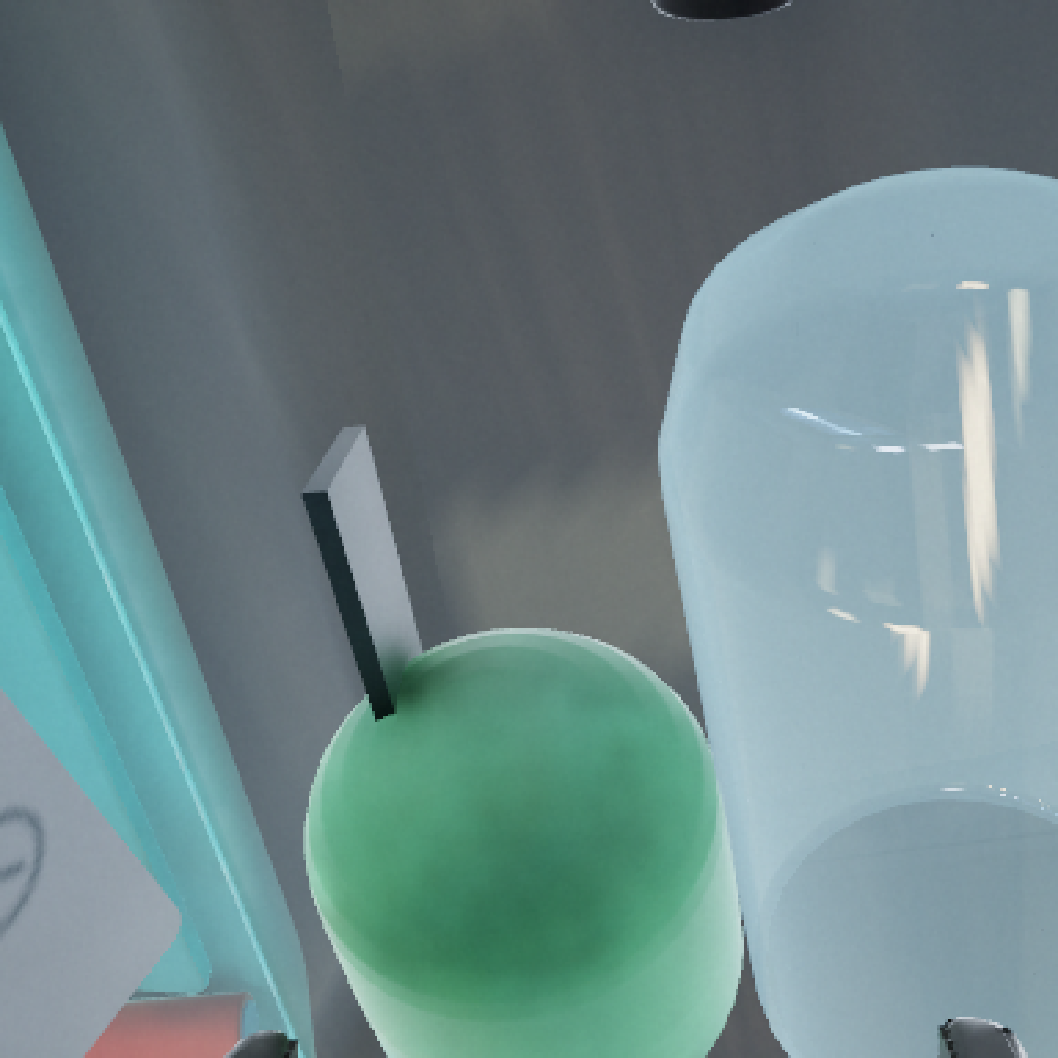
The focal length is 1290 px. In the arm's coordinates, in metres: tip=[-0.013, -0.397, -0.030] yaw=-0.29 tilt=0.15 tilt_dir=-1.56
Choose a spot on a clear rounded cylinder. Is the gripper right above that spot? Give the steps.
Clear rounded cylinder: pixel (951, 381)
Spot straight below the gripper: (611, 970)
Offset right in the picture ≈ 0.023 m
Offset up in the picture ≈ 0.054 m
Picture right, in the arm's axes = (cos(yaw), sin(yaw)) = (cos(-0.29), sin(-0.29)) = (0.958, -0.286)
Picture up, in the arm's axes = (-sin(yaw), cos(yaw)) = (0.286, 0.958)
Move = offset right × picture right + offset up × picture up = 0.023 × (0.958, -0.286) + 0.054 × (0.286, 0.958) = (0.037, 0.045) m
Goal = tip + move = (-0.013, -0.397) + (0.037, 0.045) = (0.024, -0.352) m
Distance to move = √(0.037² + 0.045²) = 0.058 m
Lined up (within 0.02 m)? 0.058 ≥ 0.02, so no
